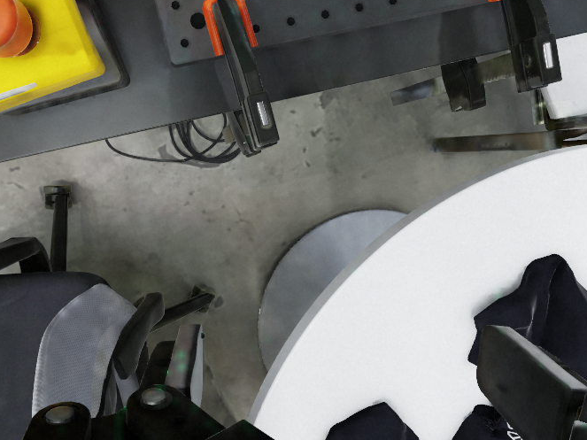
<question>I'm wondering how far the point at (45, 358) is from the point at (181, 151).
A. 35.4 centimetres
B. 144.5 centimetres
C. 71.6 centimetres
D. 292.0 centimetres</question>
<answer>C.</answer>
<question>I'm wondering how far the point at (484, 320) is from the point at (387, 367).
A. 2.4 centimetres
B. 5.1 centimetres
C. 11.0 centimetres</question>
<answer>C.</answer>
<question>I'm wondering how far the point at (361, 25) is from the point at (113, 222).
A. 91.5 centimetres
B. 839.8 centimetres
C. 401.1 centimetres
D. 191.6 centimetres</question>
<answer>A.</answer>
